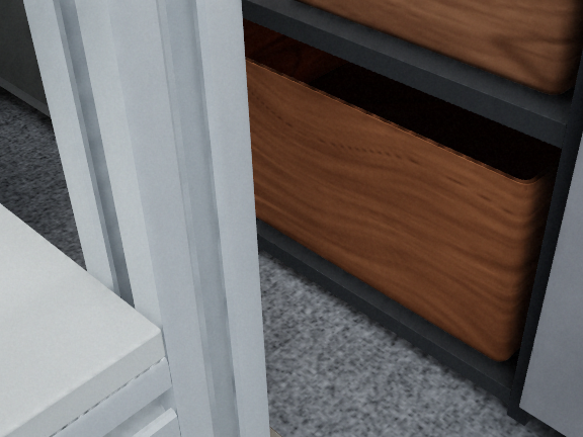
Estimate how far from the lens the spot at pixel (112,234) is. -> 9.8 inches
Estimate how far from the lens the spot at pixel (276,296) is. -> 20.7 inches
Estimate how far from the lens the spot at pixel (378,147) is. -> 17.2 inches
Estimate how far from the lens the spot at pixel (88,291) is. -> 9.9 inches
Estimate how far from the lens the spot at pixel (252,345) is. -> 10.9 inches
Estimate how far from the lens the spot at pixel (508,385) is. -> 17.3 inches
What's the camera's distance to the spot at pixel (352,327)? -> 19.8 inches
